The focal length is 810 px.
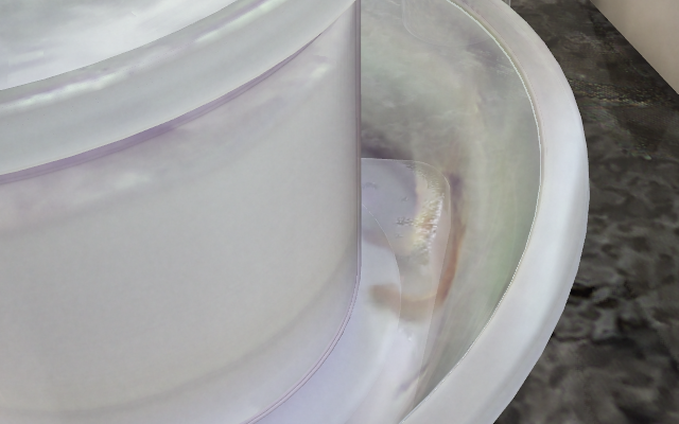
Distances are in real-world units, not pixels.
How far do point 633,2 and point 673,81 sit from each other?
0.040 m

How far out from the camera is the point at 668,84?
340mm

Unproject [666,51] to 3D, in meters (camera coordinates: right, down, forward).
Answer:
(0.134, -0.066, 0.333)

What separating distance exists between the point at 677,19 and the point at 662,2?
0.039 feet

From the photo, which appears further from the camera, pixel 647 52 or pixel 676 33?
pixel 647 52

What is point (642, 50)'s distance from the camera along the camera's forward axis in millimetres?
355

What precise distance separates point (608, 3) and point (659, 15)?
0.049 meters

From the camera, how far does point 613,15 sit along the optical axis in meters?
0.374

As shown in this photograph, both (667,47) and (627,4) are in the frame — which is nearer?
(667,47)

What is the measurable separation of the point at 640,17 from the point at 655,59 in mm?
19

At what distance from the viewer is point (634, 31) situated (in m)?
0.357

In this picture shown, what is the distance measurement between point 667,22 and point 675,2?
0.012 metres

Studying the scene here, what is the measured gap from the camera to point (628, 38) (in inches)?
14.38

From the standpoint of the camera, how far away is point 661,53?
1.110 feet

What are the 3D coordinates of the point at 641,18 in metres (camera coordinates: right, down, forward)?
(0.129, -0.083, 0.347)

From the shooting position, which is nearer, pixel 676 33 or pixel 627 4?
pixel 676 33

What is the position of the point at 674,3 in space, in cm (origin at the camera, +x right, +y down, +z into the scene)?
(13.0, -8.1, 31.5)

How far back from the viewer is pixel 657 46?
34.0 cm

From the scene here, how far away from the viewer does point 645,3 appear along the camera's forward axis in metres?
0.339

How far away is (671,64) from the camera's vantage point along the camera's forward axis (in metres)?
0.333
